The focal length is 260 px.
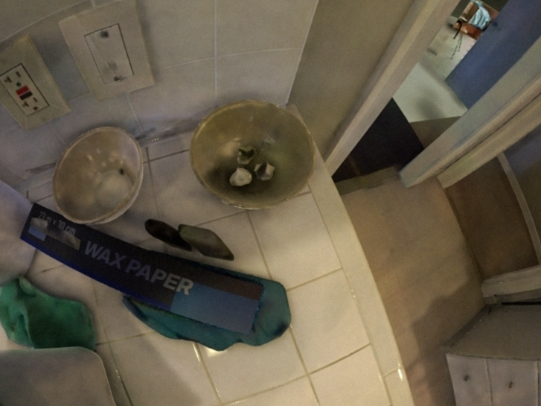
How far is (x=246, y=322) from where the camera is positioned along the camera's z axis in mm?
232

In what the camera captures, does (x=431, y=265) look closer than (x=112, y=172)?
No

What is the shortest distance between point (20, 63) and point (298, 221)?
374mm

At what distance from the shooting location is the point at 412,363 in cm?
111.9

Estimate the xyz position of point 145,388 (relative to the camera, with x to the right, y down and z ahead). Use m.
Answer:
(-0.151, 0.223, 0.235)

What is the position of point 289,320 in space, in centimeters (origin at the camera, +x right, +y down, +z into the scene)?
(2.2, 13.8, 28.6)

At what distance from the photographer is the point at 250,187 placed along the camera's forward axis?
0.34 metres

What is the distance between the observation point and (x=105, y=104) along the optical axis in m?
0.26

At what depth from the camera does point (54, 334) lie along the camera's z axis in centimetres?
22.1

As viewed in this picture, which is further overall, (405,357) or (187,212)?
(405,357)

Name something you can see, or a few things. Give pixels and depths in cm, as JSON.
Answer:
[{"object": "wax paper box", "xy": [94, 253], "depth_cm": 23.2}, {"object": "drawer", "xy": [509, 371], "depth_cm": 63.4}, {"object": "bowl", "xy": [95, 185], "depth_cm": 30.8}, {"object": "green cloth", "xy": [68, 319], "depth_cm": 23.3}]

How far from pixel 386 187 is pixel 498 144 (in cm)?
75.6

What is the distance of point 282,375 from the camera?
0.877ft

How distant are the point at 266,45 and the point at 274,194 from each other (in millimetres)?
183

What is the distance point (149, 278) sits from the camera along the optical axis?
0.23 m

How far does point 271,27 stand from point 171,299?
30.6cm

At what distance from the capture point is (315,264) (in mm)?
323

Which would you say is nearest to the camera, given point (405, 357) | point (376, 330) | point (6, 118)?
point (6, 118)
